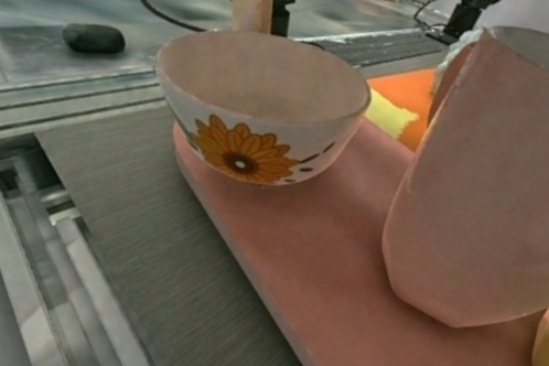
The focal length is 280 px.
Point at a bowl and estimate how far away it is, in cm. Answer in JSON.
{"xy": [258, 88], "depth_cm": 21.0}
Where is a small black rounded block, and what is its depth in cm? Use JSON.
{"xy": [79, 40], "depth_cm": 30.7}
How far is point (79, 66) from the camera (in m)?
0.30
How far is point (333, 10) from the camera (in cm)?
69.0
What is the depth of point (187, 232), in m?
0.19
